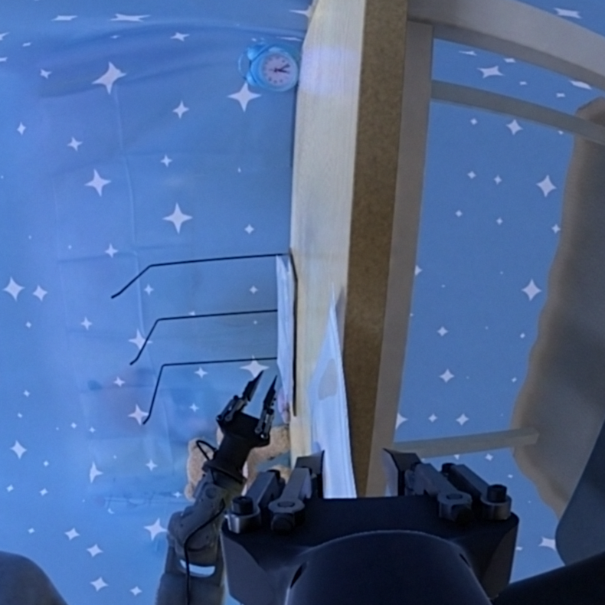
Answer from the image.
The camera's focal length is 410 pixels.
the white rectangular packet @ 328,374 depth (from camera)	305 millimetres
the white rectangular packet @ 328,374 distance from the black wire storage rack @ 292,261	441 millimetres
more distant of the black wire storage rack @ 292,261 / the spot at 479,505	the black wire storage rack @ 292,261
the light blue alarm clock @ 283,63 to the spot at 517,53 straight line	528 millimetres
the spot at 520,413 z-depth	1160 millimetres
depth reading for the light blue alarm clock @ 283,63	686 millimetres
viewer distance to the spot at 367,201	224 millimetres
